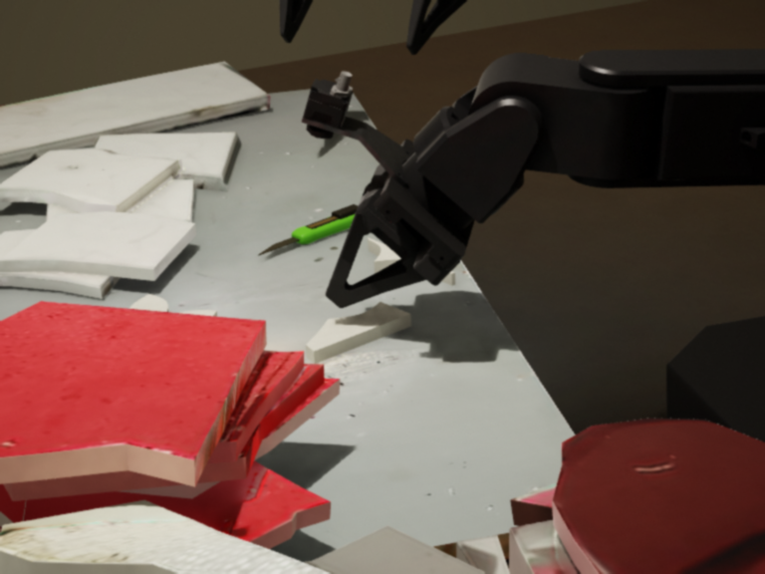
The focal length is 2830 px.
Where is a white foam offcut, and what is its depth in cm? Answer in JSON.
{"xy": [317, 351], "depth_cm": 182.5}
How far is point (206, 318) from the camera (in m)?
1.677
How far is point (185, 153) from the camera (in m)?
2.173
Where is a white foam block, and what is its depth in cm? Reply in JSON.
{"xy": [99, 247], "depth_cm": 197.8}
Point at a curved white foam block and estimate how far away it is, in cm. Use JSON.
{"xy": [57, 279], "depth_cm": 195.2}
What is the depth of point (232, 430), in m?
1.575
